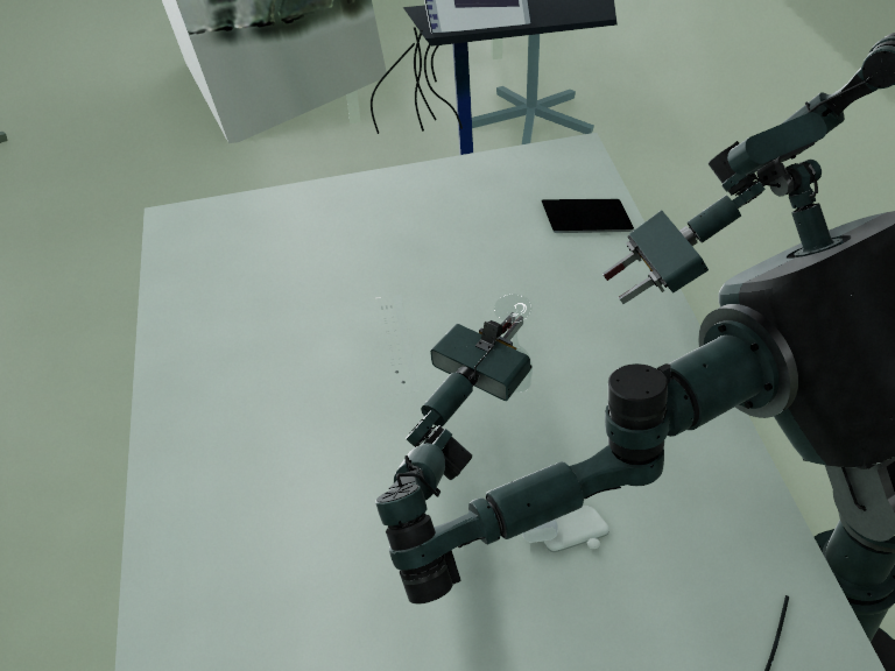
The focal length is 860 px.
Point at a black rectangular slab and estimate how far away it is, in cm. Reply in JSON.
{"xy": [582, 214], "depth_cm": 210.5}
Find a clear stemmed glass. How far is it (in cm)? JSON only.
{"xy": [521, 306], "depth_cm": 148.7}
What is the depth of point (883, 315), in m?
1.189
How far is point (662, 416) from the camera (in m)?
1.098
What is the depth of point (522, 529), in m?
1.101
